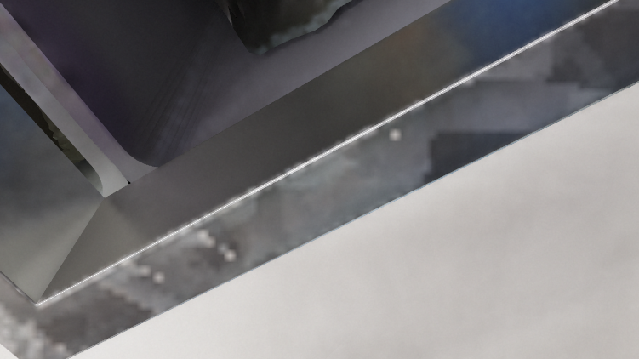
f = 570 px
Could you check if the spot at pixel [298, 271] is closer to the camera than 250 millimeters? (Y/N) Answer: Y
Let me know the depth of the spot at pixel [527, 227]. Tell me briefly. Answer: Somewhere near 123 millimeters.
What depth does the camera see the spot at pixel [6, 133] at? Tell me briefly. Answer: It's roughly 150 millimeters from the lens.
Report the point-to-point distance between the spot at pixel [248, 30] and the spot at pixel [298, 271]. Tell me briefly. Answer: It's about 354 millimeters.
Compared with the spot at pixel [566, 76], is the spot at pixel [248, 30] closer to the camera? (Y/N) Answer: N
